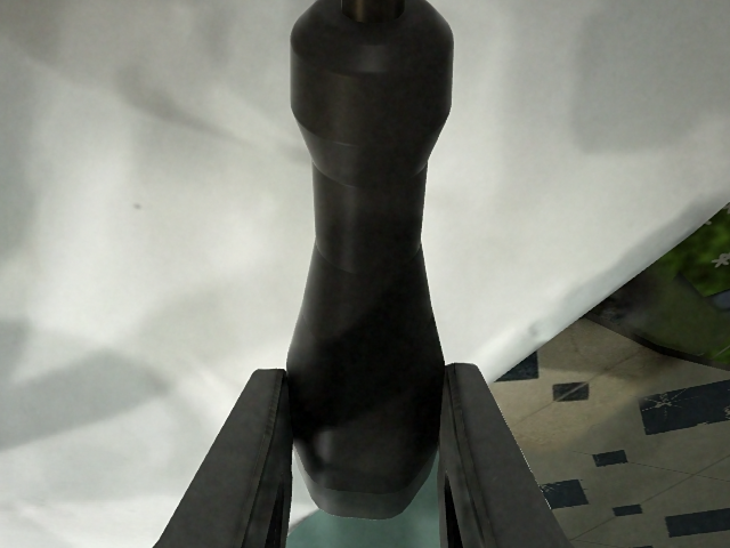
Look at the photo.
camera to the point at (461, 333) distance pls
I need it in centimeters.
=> 22.6 cm
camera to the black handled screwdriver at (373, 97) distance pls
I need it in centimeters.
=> 6.1 cm
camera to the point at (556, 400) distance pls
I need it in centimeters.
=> 113.4 cm
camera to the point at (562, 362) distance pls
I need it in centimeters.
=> 104.9 cm
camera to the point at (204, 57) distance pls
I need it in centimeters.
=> 14.9 cm
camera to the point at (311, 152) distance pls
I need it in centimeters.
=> 7.0 cm
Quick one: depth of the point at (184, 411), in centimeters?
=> 26.7 cm
